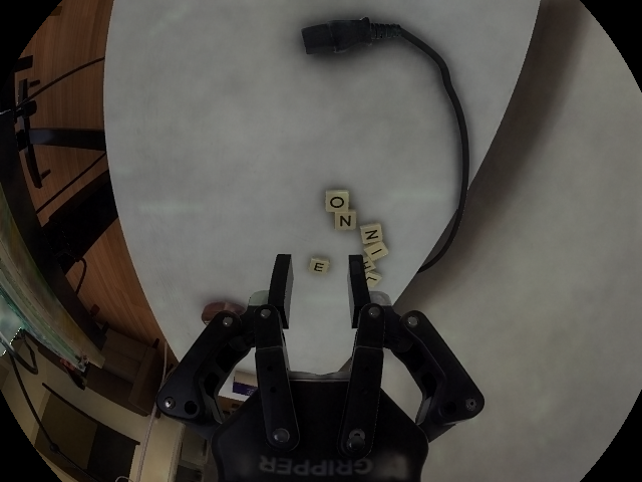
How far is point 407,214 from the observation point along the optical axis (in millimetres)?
212

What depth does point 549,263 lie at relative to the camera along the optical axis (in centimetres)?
15.0

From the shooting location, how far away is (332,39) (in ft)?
0.368

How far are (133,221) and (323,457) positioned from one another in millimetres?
285

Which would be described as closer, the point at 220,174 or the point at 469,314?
the point at 220,174

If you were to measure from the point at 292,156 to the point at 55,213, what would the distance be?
0.472 metres

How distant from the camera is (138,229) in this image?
228 millimetres

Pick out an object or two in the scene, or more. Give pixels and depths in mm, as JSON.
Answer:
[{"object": "black power cable", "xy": [335, 40], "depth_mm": 112}]

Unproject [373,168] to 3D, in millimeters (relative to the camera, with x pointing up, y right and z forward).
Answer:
(58, 42, 186)

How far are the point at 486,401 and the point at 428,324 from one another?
0.594 ft

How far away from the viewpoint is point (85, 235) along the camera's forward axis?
1.058 feet

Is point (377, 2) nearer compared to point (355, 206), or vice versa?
point (377, 2)

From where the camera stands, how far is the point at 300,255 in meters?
0.245

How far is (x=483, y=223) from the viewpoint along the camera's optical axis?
252mm

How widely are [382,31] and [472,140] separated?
11.4cm

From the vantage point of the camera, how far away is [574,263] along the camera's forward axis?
0.404ft

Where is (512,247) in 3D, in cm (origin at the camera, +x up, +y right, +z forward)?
(-0.7, 20.0, 20.0)

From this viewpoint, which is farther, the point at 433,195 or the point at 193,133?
the point at 433,195
